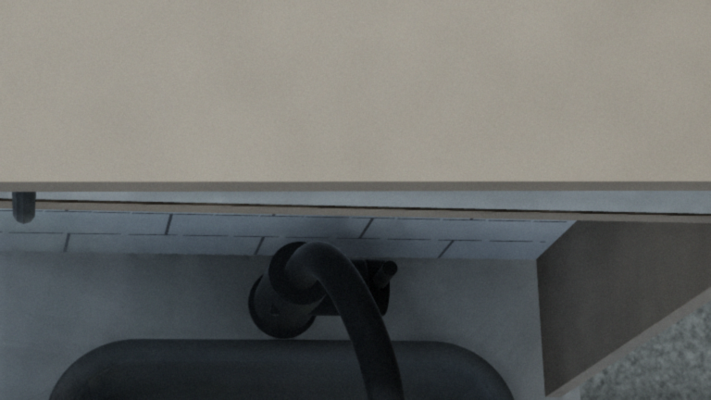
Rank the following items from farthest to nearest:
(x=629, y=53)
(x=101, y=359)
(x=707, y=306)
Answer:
(x=707, y=306)
(x=101, y=359)
(x=629, y=53)

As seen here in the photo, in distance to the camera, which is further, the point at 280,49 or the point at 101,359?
the point at 101,359

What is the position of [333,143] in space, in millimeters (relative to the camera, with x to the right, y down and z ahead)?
(-6, -16, 476)

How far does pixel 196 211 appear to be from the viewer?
24.31 inches

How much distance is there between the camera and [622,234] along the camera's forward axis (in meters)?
0.802

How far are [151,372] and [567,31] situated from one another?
1.489 ft

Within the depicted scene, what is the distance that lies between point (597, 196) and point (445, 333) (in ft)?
1.031

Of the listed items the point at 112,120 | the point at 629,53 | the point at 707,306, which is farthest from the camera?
the point at 707,306

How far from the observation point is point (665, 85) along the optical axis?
500 millimetres

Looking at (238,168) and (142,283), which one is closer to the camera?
(238,168)

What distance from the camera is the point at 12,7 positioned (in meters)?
0.471

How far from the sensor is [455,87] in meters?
0.488

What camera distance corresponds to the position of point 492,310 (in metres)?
0.928

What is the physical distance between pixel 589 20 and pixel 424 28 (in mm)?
49

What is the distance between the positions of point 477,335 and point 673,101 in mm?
436

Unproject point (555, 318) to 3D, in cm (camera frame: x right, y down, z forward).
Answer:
(10.5, 6.2, 90.2)

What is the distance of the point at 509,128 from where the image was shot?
0.487m

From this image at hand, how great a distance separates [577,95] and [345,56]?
6.7cm

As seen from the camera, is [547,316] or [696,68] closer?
[696,68]

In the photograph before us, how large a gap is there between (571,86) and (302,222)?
0.377m

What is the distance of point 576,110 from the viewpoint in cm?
49.2

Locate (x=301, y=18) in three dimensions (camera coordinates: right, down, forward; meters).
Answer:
(-0.015, -0.051, 0.486)

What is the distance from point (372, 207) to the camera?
0.622m
